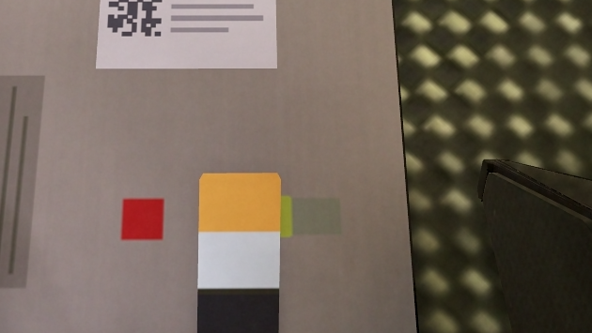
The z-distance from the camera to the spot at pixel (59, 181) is 4.3 inches.
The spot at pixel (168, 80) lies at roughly 4.5 inches from the camera.
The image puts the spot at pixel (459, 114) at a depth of 4.7 inches.
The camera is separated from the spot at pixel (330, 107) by 4.5 inches.
